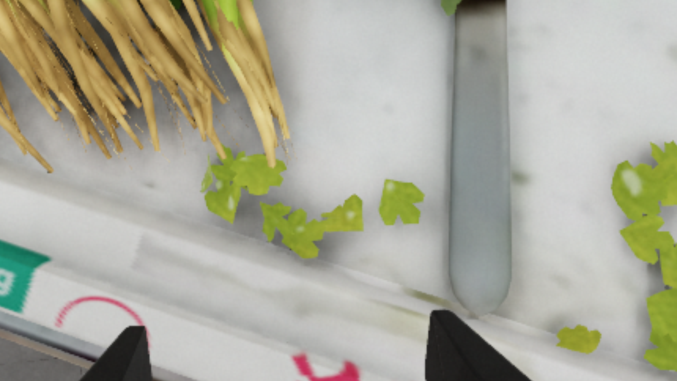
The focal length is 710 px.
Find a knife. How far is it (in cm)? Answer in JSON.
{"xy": [490, 258], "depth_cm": 21.3}
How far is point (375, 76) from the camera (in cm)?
23.1
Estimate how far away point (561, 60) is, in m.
0.224
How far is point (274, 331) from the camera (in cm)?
20.9
